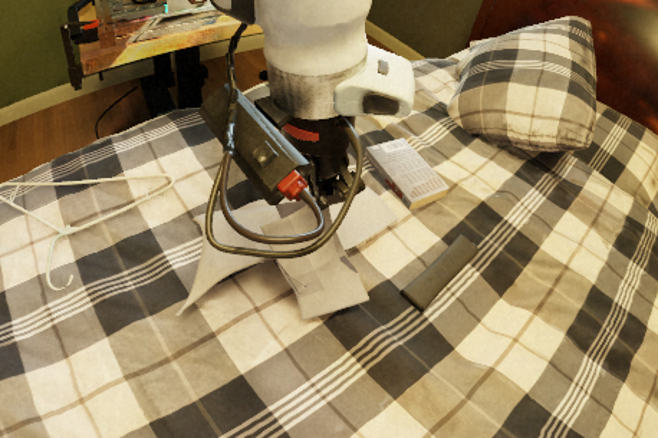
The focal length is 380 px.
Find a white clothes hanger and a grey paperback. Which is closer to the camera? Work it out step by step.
White clothes hanger: pixel (65, 231), depth ≈ 51.5 cm
Grey paperback: pixel (391, 161), depth ≈ 81.3 cm
Depths: 51.5 < 81.3
Closer: white clothes hanger
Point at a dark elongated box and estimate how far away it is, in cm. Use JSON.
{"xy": [431, 283], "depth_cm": 62.1}
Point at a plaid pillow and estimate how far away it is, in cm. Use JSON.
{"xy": [539, 108], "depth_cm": 84.5}
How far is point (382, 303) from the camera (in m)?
0.598
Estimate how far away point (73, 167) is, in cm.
62.5
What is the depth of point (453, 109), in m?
1.010
